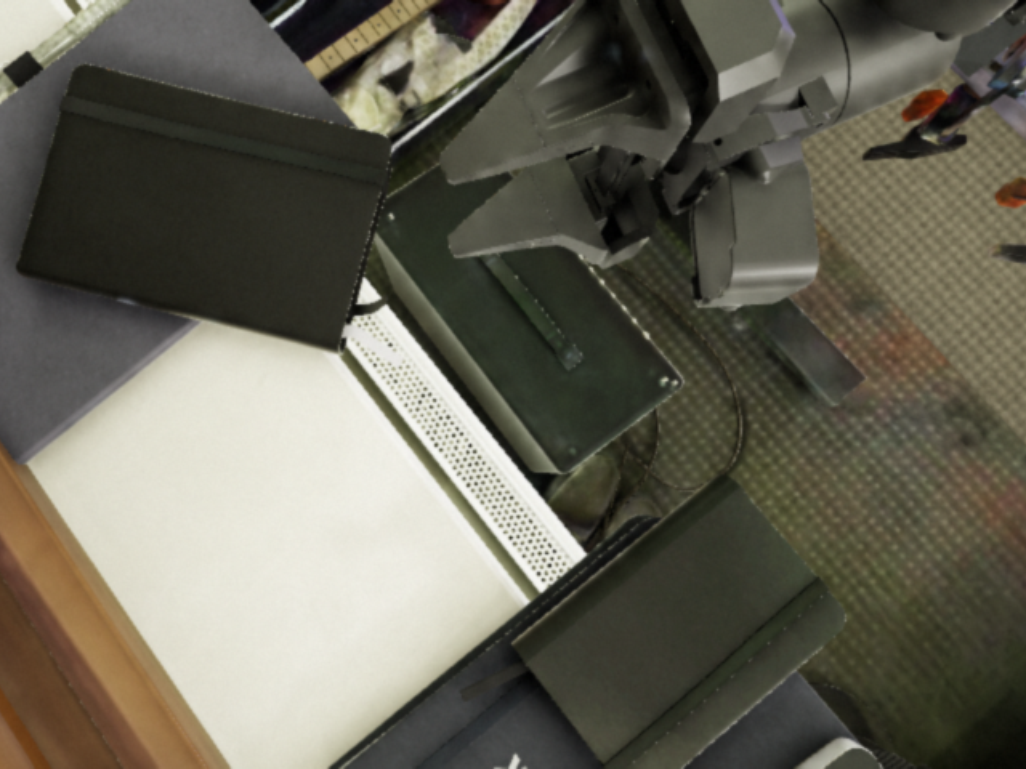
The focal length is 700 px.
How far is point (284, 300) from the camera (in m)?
0.292
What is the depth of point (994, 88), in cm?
57.0
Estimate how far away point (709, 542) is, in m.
0.264
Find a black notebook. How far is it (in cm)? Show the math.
Location: (661, 659)
Edges: (573, 725), (786, 542)
Size in pixels = √((786 − 573)² + (725 − 542)²) = 281 px
True size ≈ 10.5 cm
Distance = focal length × true size / size in pixels = 700 × 10.5 / 281 = 26.2 cm
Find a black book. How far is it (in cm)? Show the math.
Location: (151, 213)
Edges: (45, 166), (371, 247)
Size in pixels = √((371 − 45)² + (247 − 166)²) = 336 px
True size ≈ 14.4 cm
Distance = focal length × true size / size in pixels = 700 × 14.4 / 336 = 30.0 cm
